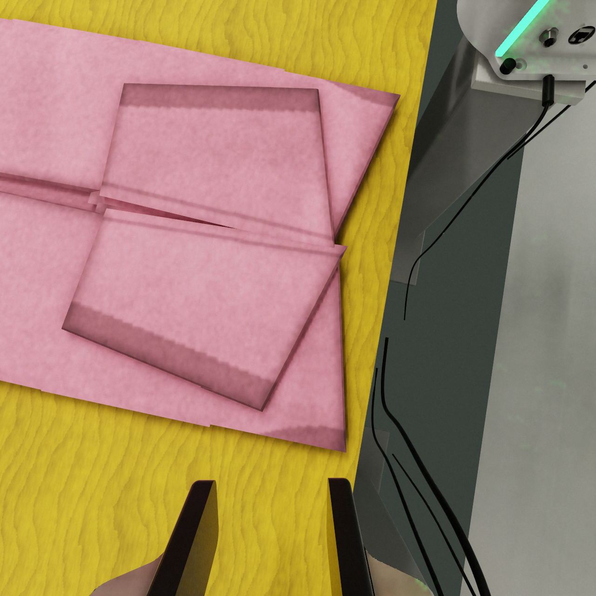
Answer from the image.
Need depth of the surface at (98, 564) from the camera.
Somewhere near 15.5 centimeters.
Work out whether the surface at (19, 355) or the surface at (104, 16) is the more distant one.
The surface at (104, 16) is further.
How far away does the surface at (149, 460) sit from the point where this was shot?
About 16.1 centimeters.
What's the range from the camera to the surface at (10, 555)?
15.5 centimeters.
